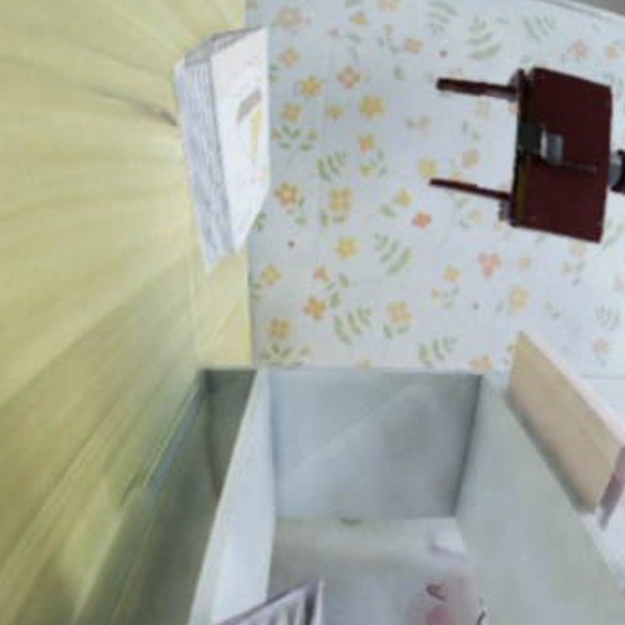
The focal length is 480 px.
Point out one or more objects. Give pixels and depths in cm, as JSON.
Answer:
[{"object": "pink photo album", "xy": [600, 465], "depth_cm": 19.6}]

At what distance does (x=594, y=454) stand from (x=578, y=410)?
1.09 inches

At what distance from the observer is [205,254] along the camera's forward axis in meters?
0.38

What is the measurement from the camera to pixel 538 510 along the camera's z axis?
23.9 centimetres

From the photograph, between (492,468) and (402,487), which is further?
(402,487)

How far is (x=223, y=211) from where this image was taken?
0.37m

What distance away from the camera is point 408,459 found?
1.267 feet

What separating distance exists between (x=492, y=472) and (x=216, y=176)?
0.30m

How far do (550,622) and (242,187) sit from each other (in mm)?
388

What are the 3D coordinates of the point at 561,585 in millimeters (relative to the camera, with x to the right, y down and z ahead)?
(132, 136, 195)

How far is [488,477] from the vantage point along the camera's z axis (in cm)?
32.7

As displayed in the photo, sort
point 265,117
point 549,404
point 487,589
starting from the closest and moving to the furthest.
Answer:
point 549,404
point 487,589
point 265,117

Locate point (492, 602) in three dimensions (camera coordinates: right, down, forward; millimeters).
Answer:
(133, 204, 281)

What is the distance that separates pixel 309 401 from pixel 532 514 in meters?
0.19

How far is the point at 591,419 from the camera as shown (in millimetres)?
209

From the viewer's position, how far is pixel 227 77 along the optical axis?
1.057 ft

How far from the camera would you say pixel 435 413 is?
373 millimetres
